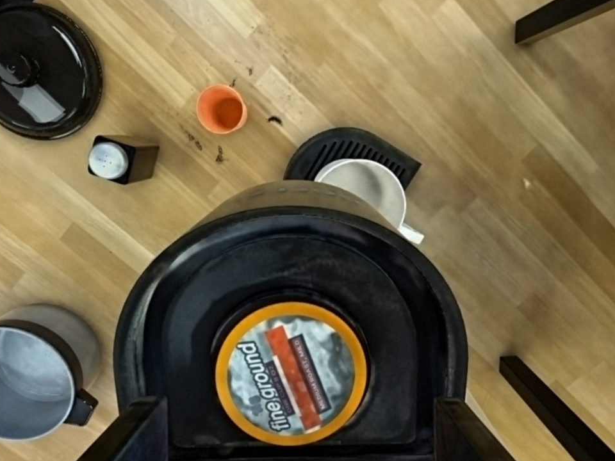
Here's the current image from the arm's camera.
width of the fine ground container seen at (296, 357)	5.0 cm
the small orange cup seen at (230, 108) width estimate	4.1 cm
